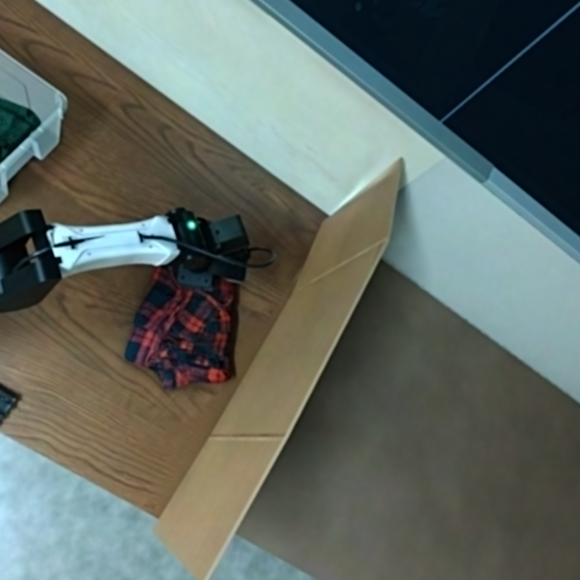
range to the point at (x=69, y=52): 102.4 centimetres
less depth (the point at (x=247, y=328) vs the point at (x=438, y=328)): the point at (x=247, y=328)
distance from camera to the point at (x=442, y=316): 126.9 centimetres
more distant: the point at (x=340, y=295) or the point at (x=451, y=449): the point at (x=451, y=449)
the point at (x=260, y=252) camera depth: 109.5 centimetres
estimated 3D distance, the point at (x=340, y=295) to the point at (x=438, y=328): 53.6 centimetres
